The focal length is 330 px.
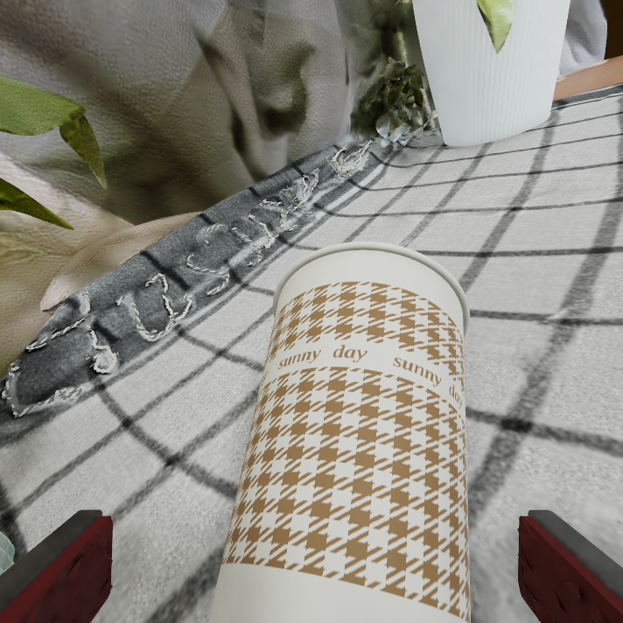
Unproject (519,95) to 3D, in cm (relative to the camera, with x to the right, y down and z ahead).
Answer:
(20.8, -21.5, 33.1)

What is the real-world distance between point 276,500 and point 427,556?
29 millimetres

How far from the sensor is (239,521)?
0.072 m

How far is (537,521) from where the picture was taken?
2.69 inches

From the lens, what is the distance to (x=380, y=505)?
0.063 meters

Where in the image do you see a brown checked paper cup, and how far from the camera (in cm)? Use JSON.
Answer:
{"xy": [388, 415], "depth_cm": 7.4}

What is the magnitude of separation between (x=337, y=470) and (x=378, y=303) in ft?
0.147

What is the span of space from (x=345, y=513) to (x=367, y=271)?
0.209 feet

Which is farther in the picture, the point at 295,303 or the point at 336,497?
the point at 295,303

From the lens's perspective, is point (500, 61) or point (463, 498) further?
point (500, 61)

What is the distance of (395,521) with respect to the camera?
0.203 feet

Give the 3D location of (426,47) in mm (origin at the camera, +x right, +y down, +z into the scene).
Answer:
(121, -278, 349)

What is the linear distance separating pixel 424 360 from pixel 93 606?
86 mm

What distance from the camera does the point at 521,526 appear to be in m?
0.070

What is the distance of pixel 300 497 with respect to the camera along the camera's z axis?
0.065 m

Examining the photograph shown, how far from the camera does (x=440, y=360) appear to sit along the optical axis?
0.089 meters

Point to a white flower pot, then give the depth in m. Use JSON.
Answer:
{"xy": [491, 92], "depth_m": 0.333}

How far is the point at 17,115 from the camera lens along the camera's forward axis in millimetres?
157

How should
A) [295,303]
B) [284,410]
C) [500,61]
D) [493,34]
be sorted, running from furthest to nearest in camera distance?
[500,61] → [493,34] → [295,303] → [284,410]
